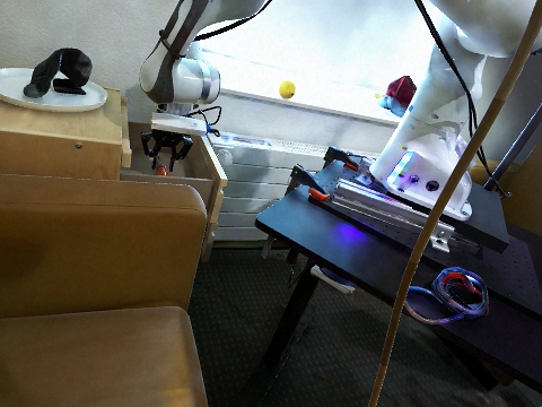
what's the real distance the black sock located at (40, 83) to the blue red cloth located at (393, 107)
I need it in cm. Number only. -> 150.7
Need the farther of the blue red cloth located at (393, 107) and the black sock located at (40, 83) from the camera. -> blue red cloth
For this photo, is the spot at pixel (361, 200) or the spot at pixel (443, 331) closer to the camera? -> spot at pixel (443, 331)
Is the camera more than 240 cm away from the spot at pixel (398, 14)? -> No
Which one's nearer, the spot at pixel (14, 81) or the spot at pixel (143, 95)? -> spot at pixel (14, 81)
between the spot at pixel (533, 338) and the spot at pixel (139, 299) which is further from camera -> spot at pixel (139, 299)
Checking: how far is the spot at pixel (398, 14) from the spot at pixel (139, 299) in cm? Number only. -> 174.3
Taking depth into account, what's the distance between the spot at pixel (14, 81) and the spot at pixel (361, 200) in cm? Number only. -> 87.1
